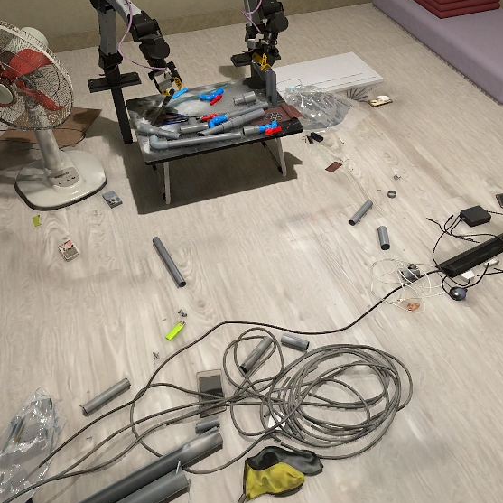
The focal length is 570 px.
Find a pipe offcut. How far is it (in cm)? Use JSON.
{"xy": [89, 408], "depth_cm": 158.6}
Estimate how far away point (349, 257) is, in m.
2.042
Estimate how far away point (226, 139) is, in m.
2.078
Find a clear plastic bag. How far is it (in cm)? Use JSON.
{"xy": [309, 103], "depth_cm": 260.5}
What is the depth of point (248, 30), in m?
2.430
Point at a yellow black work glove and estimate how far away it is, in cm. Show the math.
Location: (286, 469)
Opposite edges: (243, 481), (316, 456)
Size in the image = √((316 − 243)² + (481 − 456)²) = 77 px
True size ≈ 19.9 cm
Distance = focal length × true size ÷ size in the image = 570 × 19.9 ÷ 77 = 147.3 cm
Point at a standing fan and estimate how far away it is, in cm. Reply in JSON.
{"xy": [55, 176], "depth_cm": 230.2}
